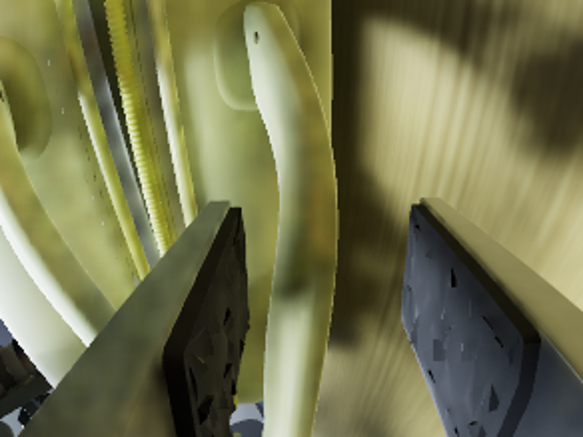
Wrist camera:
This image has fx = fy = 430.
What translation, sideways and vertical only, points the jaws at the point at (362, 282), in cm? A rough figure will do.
Right: 3 cm; down: 5 cm
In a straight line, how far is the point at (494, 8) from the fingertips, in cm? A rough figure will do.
About 7 cm
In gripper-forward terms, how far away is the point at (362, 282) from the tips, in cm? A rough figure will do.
About 10 cm
